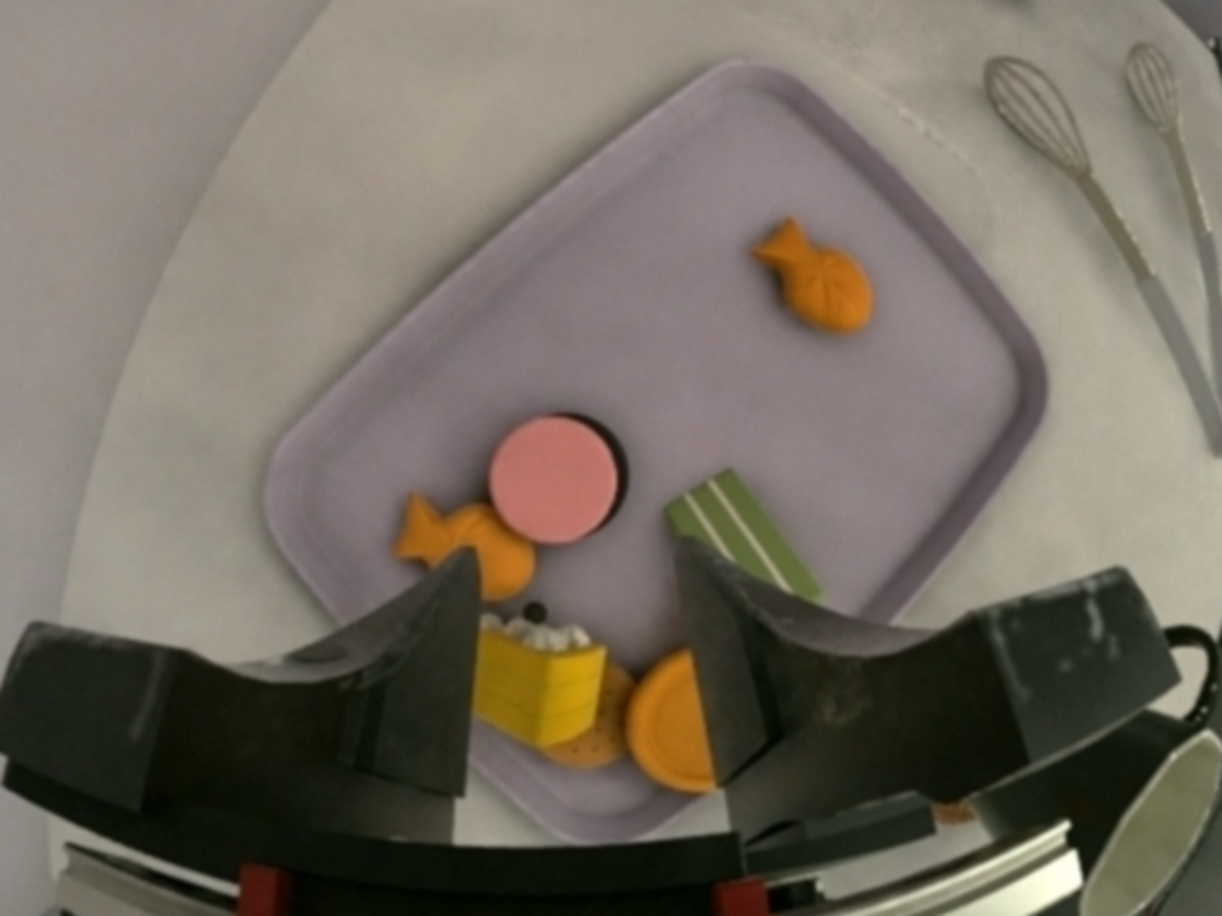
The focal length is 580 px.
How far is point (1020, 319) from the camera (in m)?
0.205
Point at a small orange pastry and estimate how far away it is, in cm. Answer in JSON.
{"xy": [832, 292], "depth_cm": 20.7}
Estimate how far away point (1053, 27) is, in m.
0.238
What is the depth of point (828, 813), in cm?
5.3
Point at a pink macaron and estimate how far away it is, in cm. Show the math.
Position in the image: (540, 503)
Edge pixels: (553, 417), (553, 543)
Apparent size = 543 - 417 = 126 px
Actual size ≈ 4.4 cm
Distance from the camera = focal length * actual size / apparent size = 580 * 4.4 / 126 = 20.3 cm
